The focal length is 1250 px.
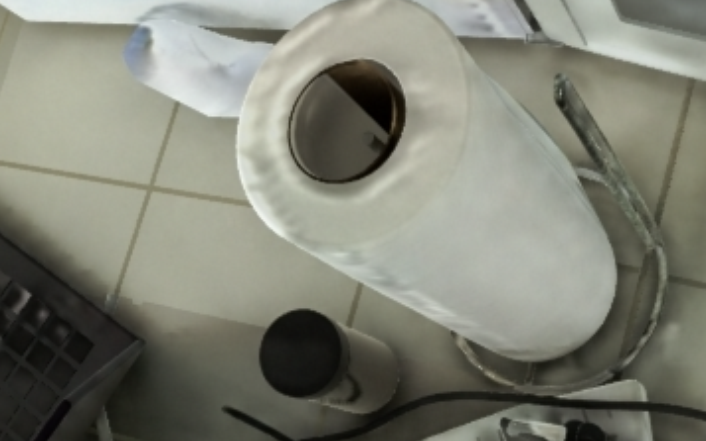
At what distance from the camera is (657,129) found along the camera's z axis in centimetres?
67.8

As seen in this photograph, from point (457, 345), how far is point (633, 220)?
131 millimetres

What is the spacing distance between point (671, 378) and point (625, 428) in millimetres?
45

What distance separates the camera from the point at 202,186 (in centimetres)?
77.4

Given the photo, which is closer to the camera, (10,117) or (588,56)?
(588,56)

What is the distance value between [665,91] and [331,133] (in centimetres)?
28.8

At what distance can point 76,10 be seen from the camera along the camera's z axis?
0.795 metres

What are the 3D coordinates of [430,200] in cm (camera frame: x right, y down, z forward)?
(2.5, -0.6, 40.2)

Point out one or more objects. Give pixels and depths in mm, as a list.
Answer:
- black cords (681, 410): 597 mm
- spice jar (303, 354): 621 mm
- paper towel roll (402, 111): 421 mm

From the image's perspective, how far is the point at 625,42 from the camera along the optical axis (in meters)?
0.648

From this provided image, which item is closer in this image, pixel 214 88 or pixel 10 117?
pixel 214 88

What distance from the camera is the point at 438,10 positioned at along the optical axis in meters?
0.683

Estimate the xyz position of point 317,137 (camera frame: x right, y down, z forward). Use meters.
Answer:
(-0.013, -0.030, 0.448)

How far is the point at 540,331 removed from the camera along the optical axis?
58.9cm

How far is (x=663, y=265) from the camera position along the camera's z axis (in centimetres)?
65.2

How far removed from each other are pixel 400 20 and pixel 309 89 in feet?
0.130

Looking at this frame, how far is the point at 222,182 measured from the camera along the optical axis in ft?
2.524
